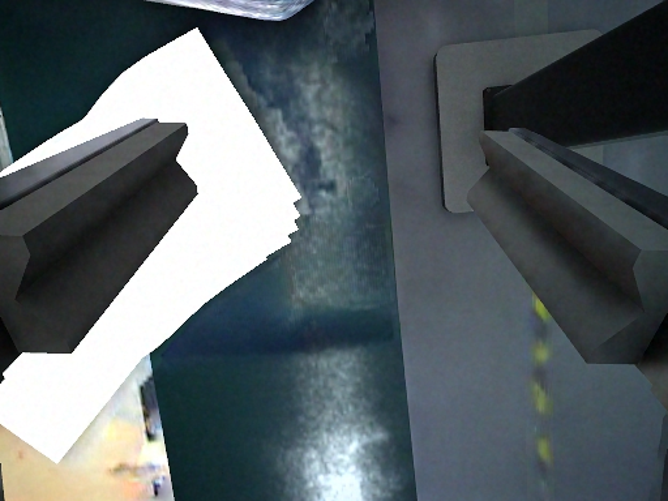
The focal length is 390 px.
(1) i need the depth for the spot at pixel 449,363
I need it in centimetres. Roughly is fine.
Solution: 116 centimetres.
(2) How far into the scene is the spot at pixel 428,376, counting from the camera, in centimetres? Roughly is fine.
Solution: 116 centimetres.
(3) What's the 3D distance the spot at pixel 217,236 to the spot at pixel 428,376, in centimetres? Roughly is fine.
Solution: 101 centimetres.
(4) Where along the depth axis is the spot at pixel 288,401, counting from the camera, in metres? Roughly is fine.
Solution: 0.34 metres.
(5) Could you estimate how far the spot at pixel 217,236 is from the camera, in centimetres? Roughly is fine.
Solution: 30 centimetres.
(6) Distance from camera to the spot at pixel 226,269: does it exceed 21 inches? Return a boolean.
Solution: False
